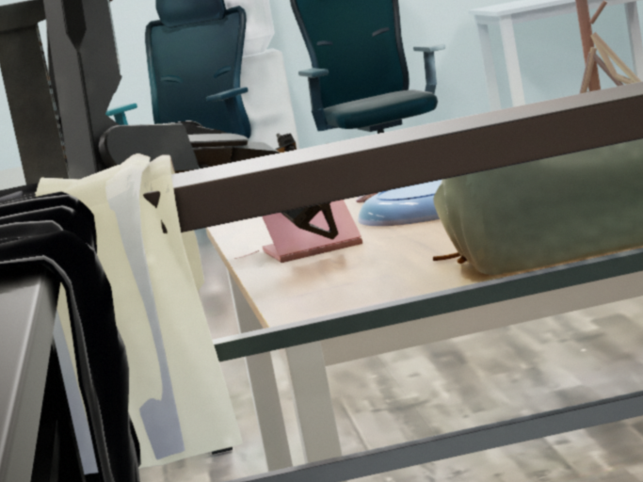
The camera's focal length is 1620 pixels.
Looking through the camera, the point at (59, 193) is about 6.5 feet away.
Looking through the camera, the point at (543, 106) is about 6.9 feet away.
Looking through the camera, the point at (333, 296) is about 7.7 feet away.
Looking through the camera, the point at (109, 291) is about 5.4 feet away.
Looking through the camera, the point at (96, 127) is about 7.6 feet away.
